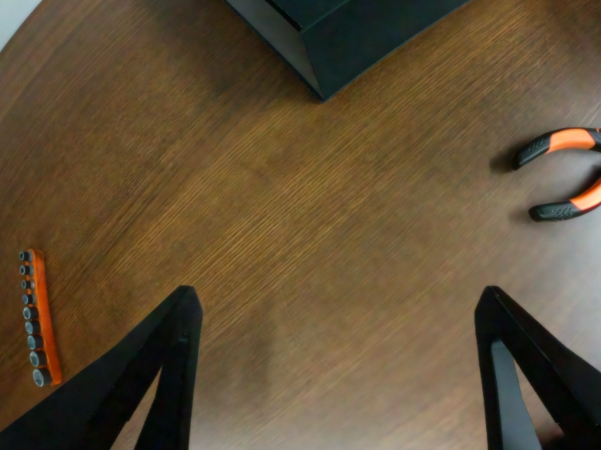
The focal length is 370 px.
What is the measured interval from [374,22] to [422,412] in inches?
9.38

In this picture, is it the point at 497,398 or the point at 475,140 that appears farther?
the point at 475,140

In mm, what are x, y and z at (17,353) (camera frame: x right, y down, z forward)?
(-292, 130, 286)

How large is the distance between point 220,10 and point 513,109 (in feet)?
0.812

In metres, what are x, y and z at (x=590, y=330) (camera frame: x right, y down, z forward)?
(0.186, 0.070, 0.180)

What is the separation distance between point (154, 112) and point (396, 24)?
0.196 meters

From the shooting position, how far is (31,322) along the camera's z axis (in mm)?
257

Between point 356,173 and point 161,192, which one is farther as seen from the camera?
point 161,192

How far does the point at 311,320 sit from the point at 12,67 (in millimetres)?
491

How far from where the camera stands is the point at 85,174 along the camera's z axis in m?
0.286

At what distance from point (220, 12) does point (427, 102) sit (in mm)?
191

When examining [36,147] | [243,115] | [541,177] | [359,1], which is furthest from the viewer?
[36,147]

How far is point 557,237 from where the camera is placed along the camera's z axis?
0.637 ft

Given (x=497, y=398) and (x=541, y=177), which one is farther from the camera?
(x=541, y=177)

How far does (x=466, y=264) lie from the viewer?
20.7 centimetres

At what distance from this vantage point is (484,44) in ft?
0.725

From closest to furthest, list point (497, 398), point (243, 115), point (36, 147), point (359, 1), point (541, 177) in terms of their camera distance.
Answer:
point (497, 398) → point (359, 1) → point (541, 177) → point (243, 115) → point (36, 147)

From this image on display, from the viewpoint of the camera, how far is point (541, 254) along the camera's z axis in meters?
0.196

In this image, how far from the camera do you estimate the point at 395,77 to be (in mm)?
233

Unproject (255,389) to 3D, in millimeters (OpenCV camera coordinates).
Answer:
(-31, 109, 227)

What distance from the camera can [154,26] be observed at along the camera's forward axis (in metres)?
0.294

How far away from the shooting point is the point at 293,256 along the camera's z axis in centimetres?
23.3

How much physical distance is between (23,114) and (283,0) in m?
0.316
